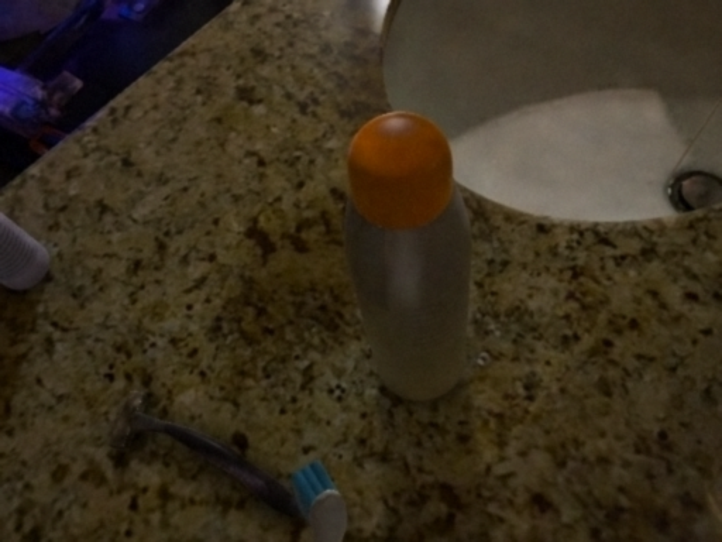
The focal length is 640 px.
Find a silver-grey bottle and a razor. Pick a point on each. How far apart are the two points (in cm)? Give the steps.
Silver-grey bottle: at (405, 277), depth ≈ 24.0 cm
Razor: at (215, 455), depth ≈ 35.4 cm
Difference in the image plane ≈ 13.9 cm
Depth difference = 35.4 − 24.0 = 11.4 cm
Distance = √(difference in the image plane² + depth difference²) = √(13.9² + 11.4²) = 18.0 cm
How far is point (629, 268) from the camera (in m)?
0.40
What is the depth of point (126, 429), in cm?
37.0
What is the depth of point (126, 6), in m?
0.70
